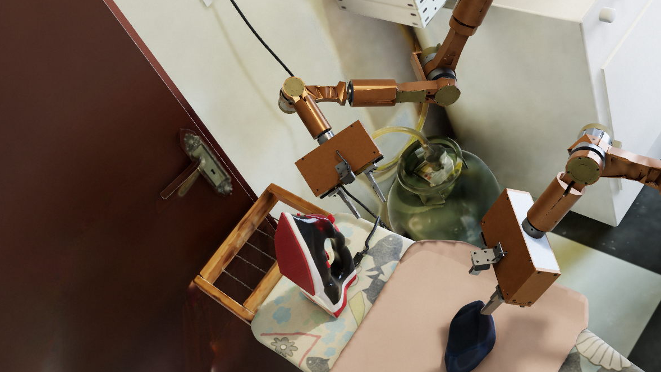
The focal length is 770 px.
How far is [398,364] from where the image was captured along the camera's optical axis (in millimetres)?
1371

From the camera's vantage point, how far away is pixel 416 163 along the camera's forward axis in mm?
2221

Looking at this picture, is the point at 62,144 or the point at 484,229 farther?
the point at 62,144

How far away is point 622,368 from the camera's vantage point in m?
1.225

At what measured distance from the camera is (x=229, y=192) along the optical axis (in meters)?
1.734

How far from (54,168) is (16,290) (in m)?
0.260

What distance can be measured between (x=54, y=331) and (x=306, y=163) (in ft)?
2.055

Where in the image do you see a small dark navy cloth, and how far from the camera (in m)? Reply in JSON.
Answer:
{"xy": [466, 350], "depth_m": 1.307}

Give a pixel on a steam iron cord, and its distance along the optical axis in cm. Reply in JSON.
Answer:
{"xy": [243, 17], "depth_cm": 166.7}

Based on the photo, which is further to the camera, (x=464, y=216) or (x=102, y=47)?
(x=464, y=216)

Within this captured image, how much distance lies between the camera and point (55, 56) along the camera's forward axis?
134.2 centimetres

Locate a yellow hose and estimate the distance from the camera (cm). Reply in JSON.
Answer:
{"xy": [417, 134], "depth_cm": 203.3}

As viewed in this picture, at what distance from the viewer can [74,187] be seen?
4.828ft

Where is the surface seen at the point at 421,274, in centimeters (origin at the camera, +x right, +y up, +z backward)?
(17.5, -16.9, -147.0)

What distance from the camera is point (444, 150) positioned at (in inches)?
83.02

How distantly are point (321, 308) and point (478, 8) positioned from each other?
67.8 cm

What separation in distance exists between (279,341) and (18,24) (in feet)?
2.449

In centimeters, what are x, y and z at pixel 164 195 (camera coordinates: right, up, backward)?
(-34.4, -2.0, -158.8)

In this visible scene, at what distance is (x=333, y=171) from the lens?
1.517m

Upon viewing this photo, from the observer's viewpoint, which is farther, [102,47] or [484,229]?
[102,47]
